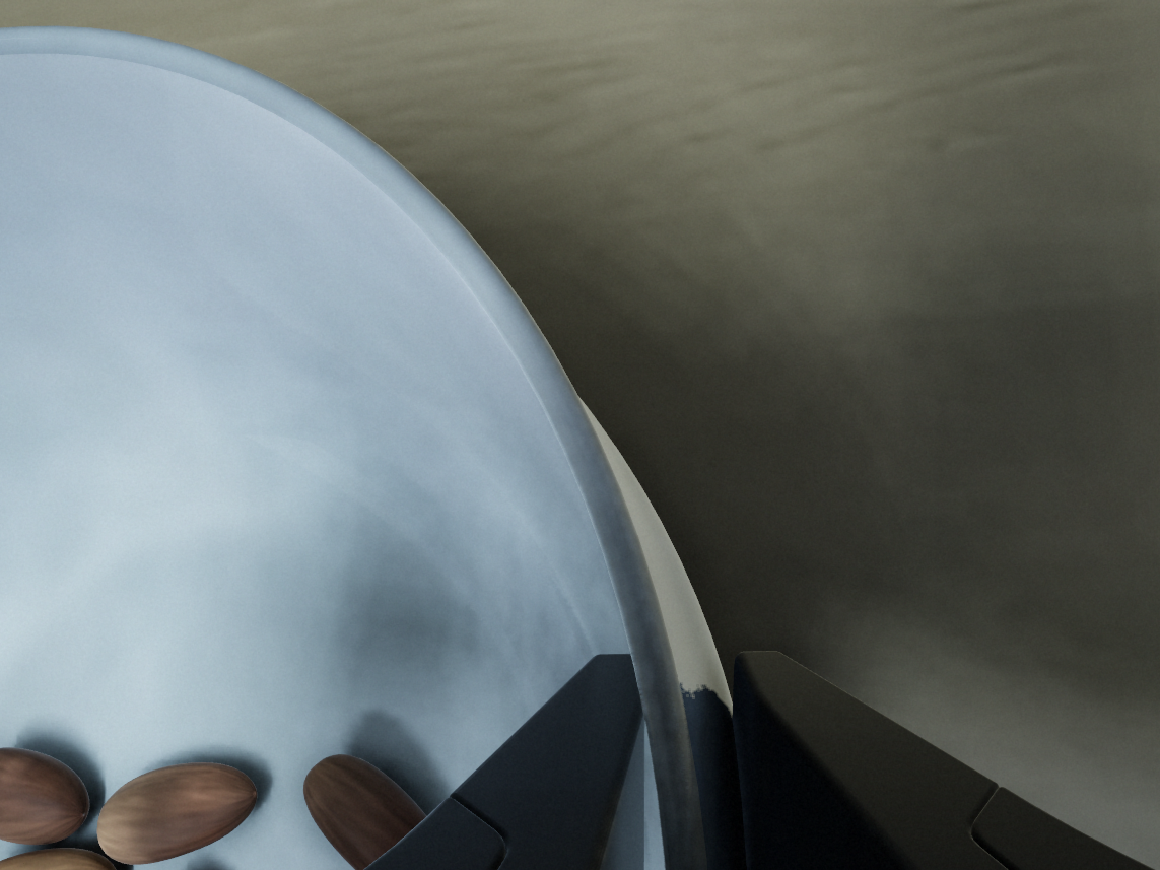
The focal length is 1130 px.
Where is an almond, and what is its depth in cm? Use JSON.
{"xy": [224, 798], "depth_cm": 14.8}
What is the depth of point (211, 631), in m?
0.164
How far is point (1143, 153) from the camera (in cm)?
16.7
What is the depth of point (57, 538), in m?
0.175
